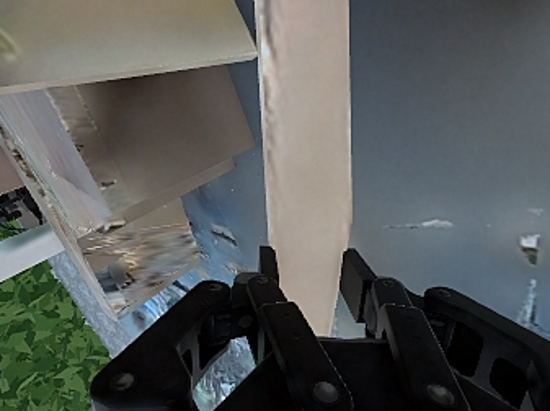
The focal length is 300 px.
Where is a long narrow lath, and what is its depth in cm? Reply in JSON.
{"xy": [317, 243], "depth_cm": 15.9}
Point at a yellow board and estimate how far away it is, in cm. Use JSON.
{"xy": [154, 2], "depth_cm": 21.8}
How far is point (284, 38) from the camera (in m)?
0.131
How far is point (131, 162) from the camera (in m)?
0.234
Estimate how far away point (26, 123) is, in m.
0.272
